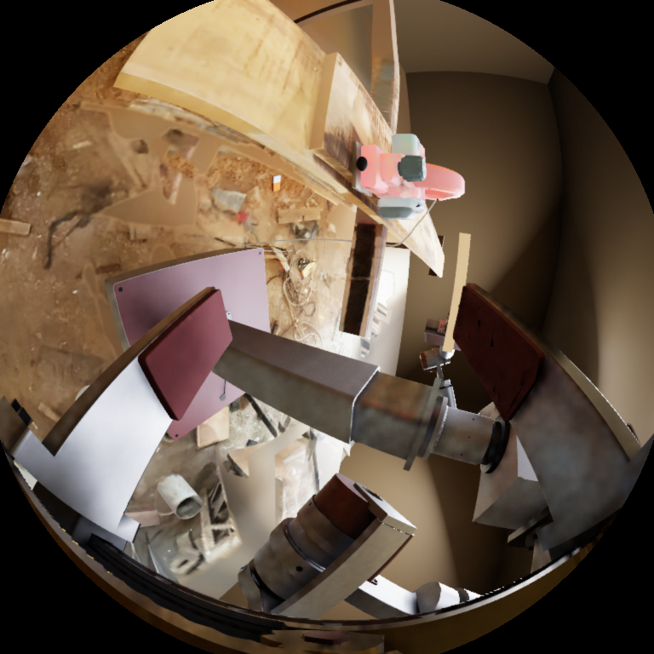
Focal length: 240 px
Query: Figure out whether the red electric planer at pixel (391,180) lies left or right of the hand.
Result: Right, that's it.
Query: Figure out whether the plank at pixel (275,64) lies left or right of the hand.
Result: Left, that's it.
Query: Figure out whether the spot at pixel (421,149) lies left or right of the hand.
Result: Right, that's it.
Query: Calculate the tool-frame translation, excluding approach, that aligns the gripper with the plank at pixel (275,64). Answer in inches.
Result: You'd move 2.7 inches left and 8.3 inches up.
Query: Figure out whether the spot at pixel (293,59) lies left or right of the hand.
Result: Left, that's it.
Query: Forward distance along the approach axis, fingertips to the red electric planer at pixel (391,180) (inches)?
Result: Around 11.2 inches forward.
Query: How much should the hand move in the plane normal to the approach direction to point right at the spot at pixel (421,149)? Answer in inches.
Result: You'd move 5.9 inches right and 6.3 inches up.
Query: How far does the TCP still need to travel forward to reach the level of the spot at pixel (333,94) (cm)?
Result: Close to 24.5 centimeters.
